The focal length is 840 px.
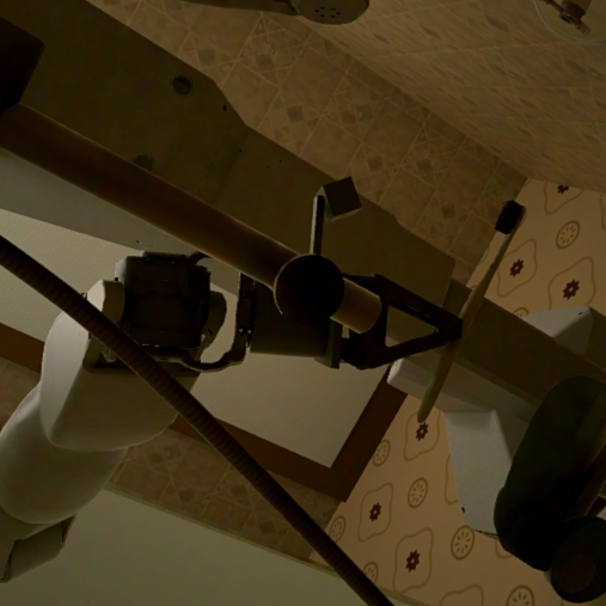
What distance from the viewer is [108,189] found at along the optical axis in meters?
0.47

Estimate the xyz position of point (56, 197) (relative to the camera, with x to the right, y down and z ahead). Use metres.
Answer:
(-0.332, -0.142, 1.155)

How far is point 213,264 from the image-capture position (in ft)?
3.87

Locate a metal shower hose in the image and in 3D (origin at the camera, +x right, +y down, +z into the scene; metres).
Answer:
[122, 341], at (-0.102, 0.022, 0.486)

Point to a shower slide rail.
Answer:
(51, 144)

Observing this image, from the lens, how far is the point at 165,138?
1.04 metres

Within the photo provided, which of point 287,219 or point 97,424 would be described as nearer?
point 97,424

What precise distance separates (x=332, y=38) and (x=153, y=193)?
2.08 m

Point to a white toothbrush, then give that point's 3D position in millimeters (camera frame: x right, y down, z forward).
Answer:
(513, 218), at (159, -64, 631)

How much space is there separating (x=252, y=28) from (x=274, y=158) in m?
1.37

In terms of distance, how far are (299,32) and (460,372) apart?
144.2 centimetres

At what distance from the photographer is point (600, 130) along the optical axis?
184.6 cm

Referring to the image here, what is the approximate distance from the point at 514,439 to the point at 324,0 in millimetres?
861

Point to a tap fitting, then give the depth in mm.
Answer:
[592,554], 598 mm

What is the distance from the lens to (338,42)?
7.953 ft

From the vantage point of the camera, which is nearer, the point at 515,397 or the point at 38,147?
the point at 38,147

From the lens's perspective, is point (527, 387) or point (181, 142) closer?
point (181, 142)

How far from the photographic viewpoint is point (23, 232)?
233.4 cm

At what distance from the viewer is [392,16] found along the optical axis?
1.90 metres

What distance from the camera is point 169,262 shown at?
1.905 feet

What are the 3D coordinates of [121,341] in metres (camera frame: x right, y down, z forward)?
(-0.103, 0.022, 0.486)
